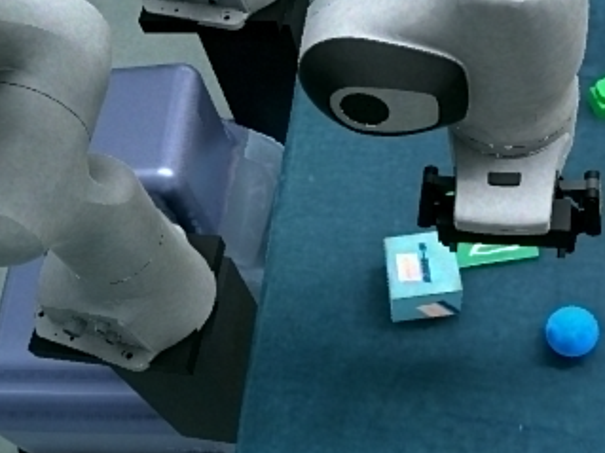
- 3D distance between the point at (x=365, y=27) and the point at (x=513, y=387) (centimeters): 50
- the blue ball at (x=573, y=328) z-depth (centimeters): 88
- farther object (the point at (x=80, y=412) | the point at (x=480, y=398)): point at (x=80, y=412)
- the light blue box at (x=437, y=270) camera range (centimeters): 93
